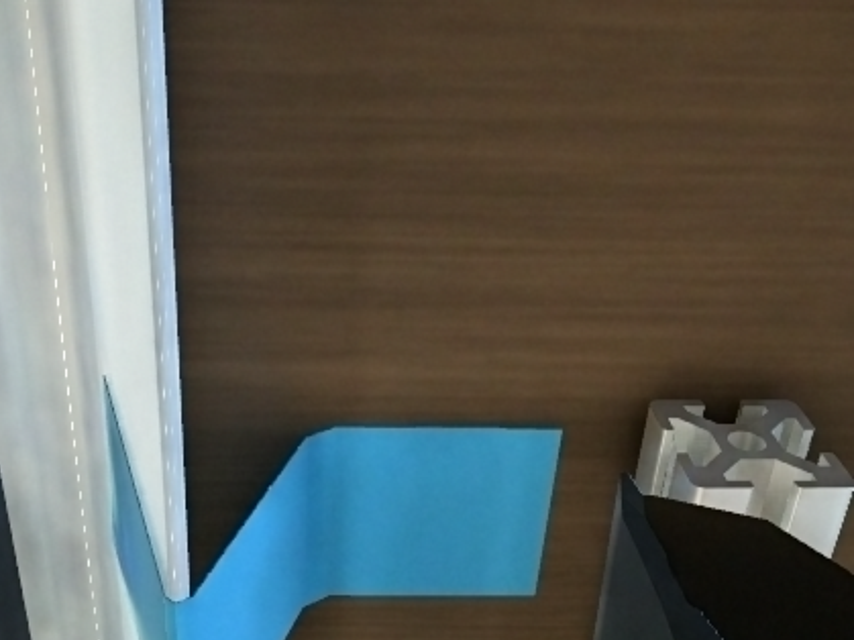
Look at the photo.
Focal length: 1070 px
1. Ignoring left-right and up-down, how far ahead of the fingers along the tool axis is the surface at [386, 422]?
It's 61 mm.
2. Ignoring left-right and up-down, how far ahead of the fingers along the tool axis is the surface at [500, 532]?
It's 61 mm.
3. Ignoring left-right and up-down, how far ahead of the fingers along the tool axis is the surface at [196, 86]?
It's 59 mm.
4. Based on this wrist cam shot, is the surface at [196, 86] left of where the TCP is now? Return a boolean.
true
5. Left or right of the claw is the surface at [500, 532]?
Pretty sure it's right.
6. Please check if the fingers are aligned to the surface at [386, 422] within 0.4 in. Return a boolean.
false
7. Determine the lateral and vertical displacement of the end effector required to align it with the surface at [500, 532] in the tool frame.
It's 26 mm right and 40 mm down.
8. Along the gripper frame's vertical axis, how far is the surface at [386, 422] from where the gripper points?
Go 21 mm down.
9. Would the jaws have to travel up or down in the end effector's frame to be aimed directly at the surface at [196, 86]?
Go up.
